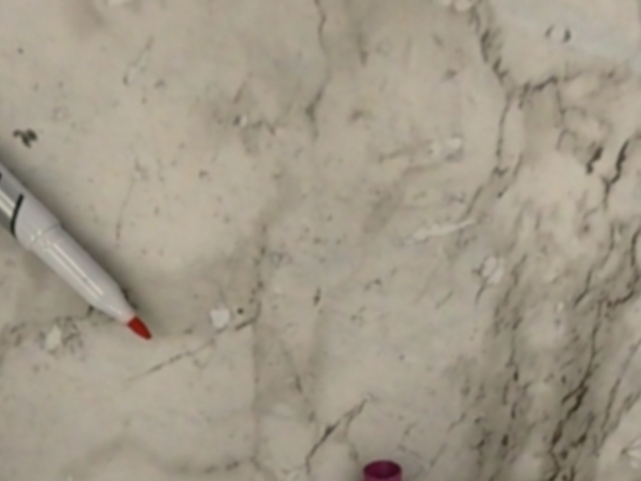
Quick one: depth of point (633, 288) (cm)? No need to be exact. Around 16 centimeters.
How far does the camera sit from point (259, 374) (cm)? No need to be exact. Around 18 centimeters.
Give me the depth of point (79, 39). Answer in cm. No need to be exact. Around 17 centimeters.
